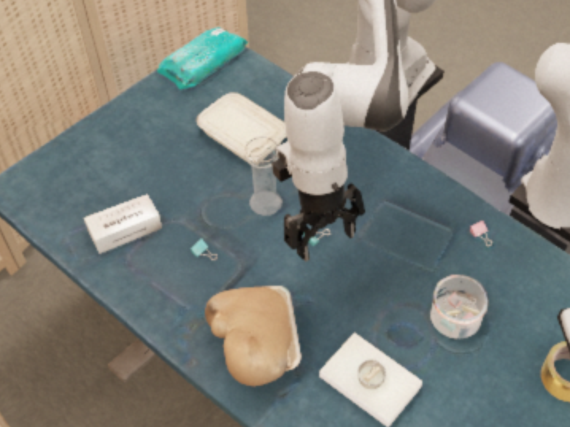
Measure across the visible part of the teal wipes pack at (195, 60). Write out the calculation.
Actual span ≈ 18.8 cm
Edges: (169, 79), (235, 34)
Span in pixels = sqrt((235 - 169)^2 + (79 - 34)^2) = 80 px
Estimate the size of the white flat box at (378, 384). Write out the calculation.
Actual span ≈ 15.9 cm
Edges: (335, 352), (406, 405)
Span in pixels = sqrt((406 - 335)^2 + (405 - 352)^2) = 89 px
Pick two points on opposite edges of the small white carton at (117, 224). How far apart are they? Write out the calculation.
Actual span ≈ 13.5 cm
Edges: (90, 236), (156, 209)
Span in pixels = sqrt((156 - 90)^2 + (236 - 209)^2) = 71 px
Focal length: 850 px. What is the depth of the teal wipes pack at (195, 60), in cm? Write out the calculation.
Distance = focal length * actual span / span in pixels = 850 * 18.8 / 80 = 199.8 cm
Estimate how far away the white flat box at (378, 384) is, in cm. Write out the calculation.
Distance = focal length * actual span / span in pixels = 850 * 15.9 / 89 = 151.9 cm
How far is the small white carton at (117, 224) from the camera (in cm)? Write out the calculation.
Distance = focal length * actual span / span in pixels = 850 * 13.5 / 71 = 161.6 cm
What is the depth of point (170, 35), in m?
2.521
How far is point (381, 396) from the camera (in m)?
1.486
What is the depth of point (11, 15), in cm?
203.6
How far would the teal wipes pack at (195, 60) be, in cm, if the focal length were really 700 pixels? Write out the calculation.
Distance = focal length * actual span / span in pixels = 700 * 18.8 / 80 = 164.5 cm
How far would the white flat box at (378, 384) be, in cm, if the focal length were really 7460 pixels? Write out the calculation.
Distance = focal length * actual span / span in pixels = 7460 * 15.9 / 89 = 1332.7 cm
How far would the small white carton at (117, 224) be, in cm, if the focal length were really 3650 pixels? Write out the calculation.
Distance = focal length * actual span / span in pixels = 3650 * 13.5 / 71 = 694.0 cm
